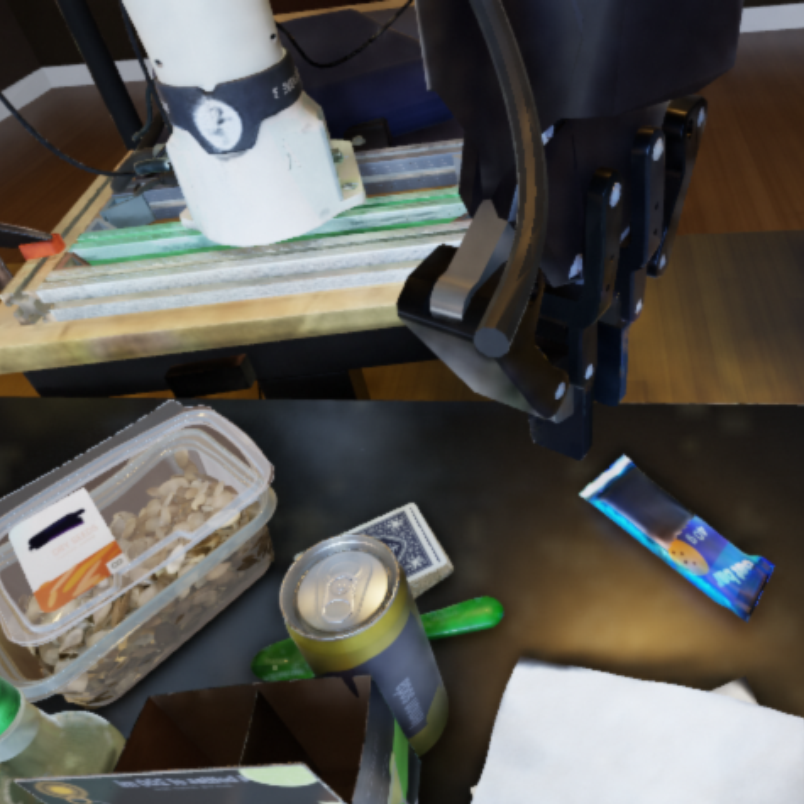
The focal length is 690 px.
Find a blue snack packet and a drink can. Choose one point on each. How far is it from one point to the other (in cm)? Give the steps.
Blue snack packet: pixel (657, 508), depth ≈ 48.3 cm
Drink can: pixel (354, 616), depth ≈ 30.1 cm
Gap across the image ≈ 17.5 cm
Depth gap = 48.3 - 30.1 = 18.2 cm
Total distance = √(gap across the image² + depth gap²) = √(17.5² + 18.2²) = 25.2 cm
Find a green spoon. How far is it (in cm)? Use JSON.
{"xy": [439, 627], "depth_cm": 44.1}
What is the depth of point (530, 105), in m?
0.121
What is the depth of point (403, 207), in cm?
70.7
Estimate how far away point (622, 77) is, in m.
0.136
